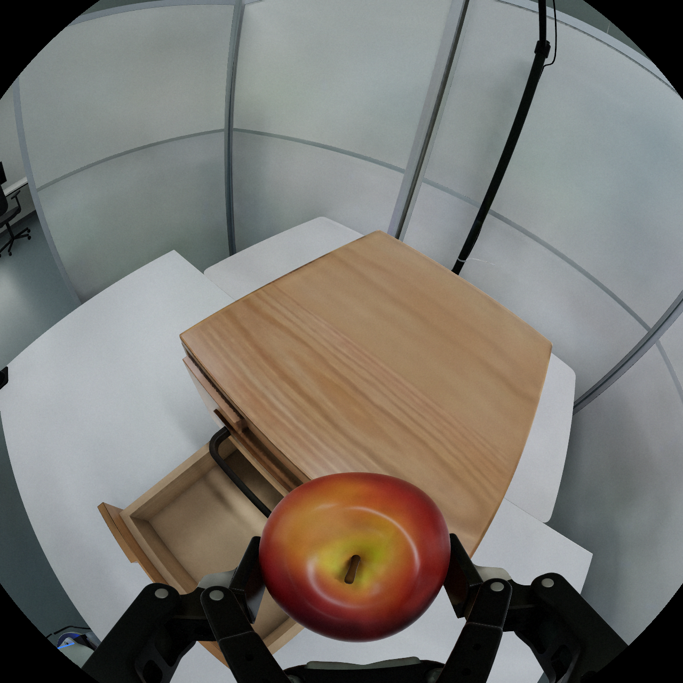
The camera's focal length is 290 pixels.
> Camera-to-spot at pixel 386,397 range? A rough figure will do. Don't use digits.
twenty-five centimetres
> How far away from the viewer does the spot at pixel 287,533 sit? A rough figure will do. Don't use digits.
nine centimetres
> i need the depth for the red apple near 360,590
A rough figure will do. Don't use digits.
seven centimetres
> Tell me if the spot at pixel 145,356 is farther away than the spot at pixel 330,289. Reply YES or NO.
YES
> Which is nearer to us in this shot, the spot at pixel 147,558 or the spot at pixel 262,549?
the spot at pixel 262,549
> How far away does the spot at pixel 158,418 sit from the point where this was shot? A rough figure will do. Don't use digits.
fifty-one centimetres
